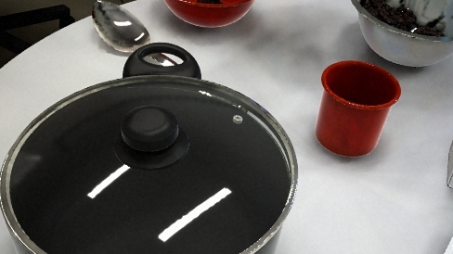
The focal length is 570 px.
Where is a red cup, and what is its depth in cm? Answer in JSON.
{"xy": [368, 100], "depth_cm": 71.0}
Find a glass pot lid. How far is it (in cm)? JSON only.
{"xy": [179, 181], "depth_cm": 45.1}
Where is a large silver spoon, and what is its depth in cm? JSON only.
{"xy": [116, 32], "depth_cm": 81.1}
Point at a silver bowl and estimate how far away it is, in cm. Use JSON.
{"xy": [451, 13], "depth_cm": 86.9}
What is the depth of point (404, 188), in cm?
66.3
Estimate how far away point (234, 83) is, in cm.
77.1
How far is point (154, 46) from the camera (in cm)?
61.1
